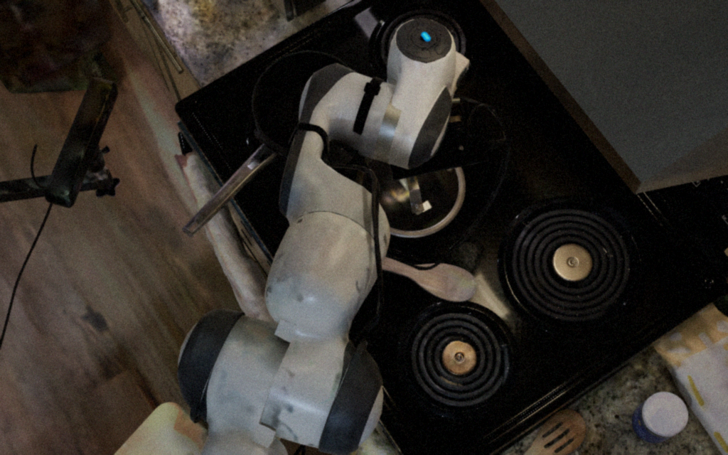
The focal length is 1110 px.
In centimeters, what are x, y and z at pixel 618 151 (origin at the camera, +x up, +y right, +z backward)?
(6.7, 22.4, -97.8)

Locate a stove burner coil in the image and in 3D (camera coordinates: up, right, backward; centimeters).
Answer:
[462,362], at (-20.6, 15.1, -170.2)

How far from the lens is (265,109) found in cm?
183.7

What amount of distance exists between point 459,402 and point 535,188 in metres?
0.376

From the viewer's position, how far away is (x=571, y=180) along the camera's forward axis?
71.38 inches

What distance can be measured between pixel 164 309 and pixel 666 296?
4.420ft

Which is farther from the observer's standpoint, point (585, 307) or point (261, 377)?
point (585, 307)

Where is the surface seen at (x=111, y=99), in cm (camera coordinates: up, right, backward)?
(16.3, -32.3, -142.2)

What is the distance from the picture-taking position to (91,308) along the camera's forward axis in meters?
2.694

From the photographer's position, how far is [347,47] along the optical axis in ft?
6.240

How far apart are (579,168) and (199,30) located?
70.9cm

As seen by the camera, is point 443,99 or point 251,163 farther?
point 251,163

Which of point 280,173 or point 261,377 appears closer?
point 261,377

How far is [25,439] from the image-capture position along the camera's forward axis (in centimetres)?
259.0

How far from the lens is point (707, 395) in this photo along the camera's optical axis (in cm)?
168.9

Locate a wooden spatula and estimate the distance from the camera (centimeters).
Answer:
(575, 434), 171.8 centimeters

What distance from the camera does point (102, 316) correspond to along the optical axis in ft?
8.814

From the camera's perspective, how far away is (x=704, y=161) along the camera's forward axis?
3.143 feet

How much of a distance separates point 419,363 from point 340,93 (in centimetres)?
54.7
